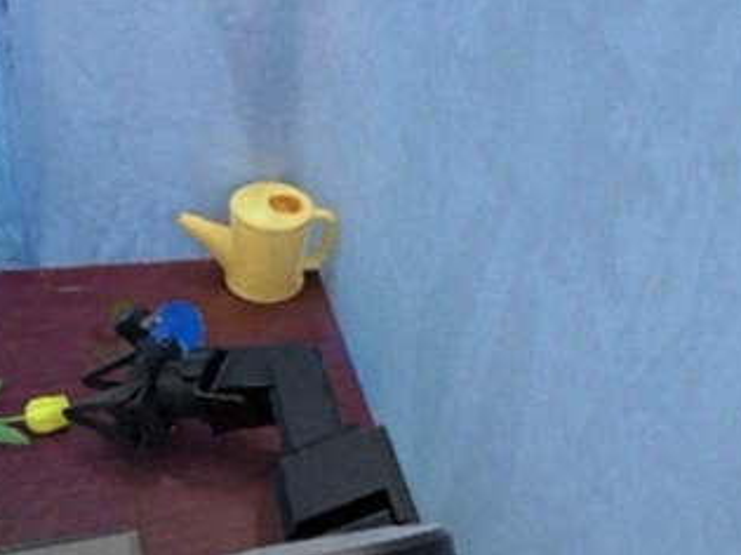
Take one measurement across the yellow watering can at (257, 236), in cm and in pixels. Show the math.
Actual span ≈ 13.7 cm
Edges: (221, 267), (307, 196)
Apparent span = √((307 - 221)² + (267 - 196)²) = 112 px
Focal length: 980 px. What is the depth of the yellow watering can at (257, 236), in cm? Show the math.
Depth = focal length × actual span / apparent span = 980 × 13.7 / 112 = 119.9 cm
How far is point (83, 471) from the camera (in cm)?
97.5
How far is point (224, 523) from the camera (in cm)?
96.7
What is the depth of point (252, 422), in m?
0.948
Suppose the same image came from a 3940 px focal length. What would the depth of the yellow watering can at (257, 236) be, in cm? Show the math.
Depth = focal length × actual span / apparent span = 3940 × 13.7 / 112 = 481.9 cm
